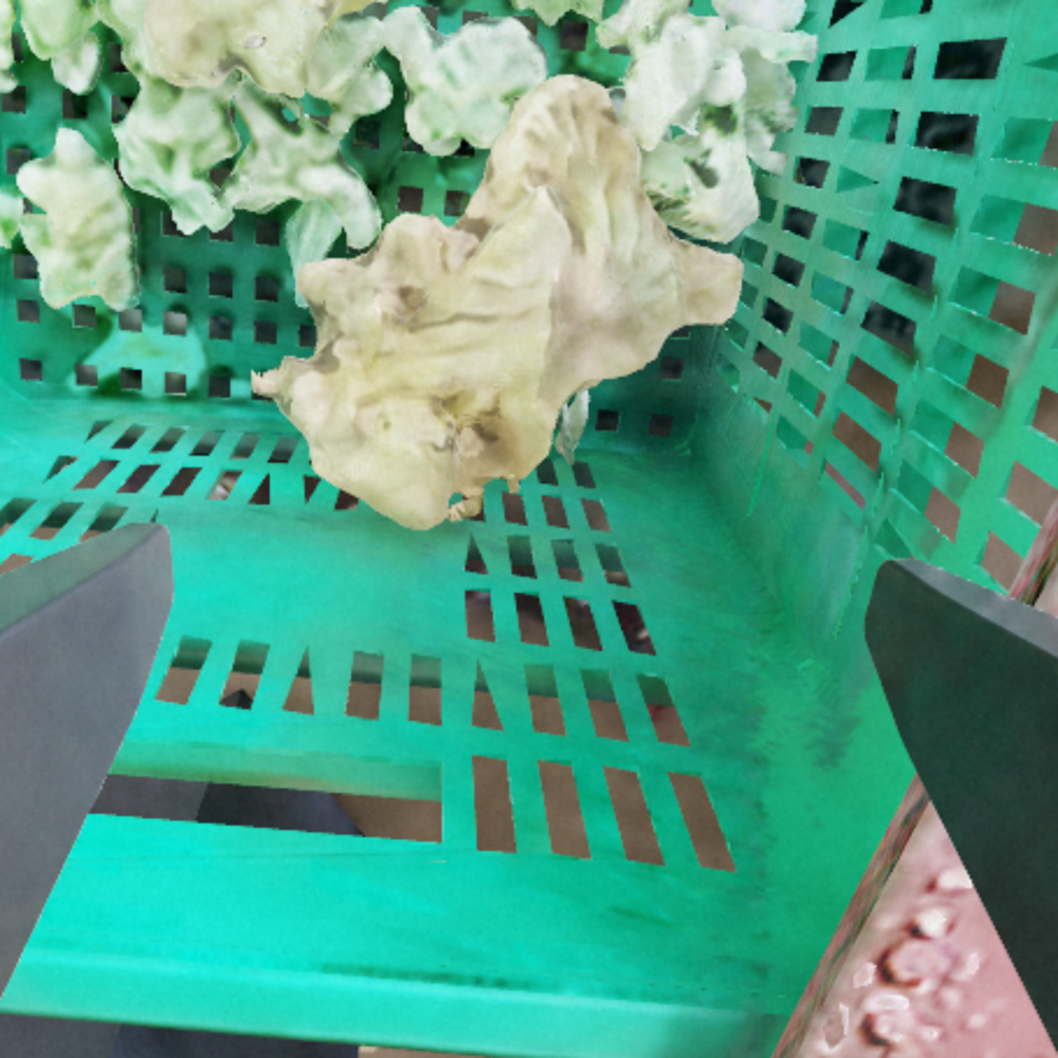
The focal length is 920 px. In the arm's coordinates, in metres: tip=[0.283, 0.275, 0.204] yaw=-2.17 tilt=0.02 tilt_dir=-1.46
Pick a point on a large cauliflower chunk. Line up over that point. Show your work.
Large cauliflower chunk: at (391, 417)
Where the gripper would land: (479, 264)
Gap right in the picture ≈ -0.028 m
Gap up in the picture ≈ -0.052 m
Picture right, in the arm's axes = (cos(yaw), sin(yaw)) = (cos(-2.17), sin(-2.17)) = (-0.564, -0.826)
Picture up, in the arm's axes = (-sin(yaw), cos(yaw)) = (0.826, -0.564)
Move = gap right × picture right + gap up × picture up = -0.028 × (-0.564, -0.826) + (-0.052) × (0.826, -0.564) = (-0.027, 0.052) m
Target = tip + move = (0.283, 0.275) + (-0.027, 0.052) = (0.256, 0.327) m
Distance to move = √((-0.027)² + 0.052²) = 0.059 m
Lined up already (within 0.02 m)? 0.059 ≥ 0.02, so no
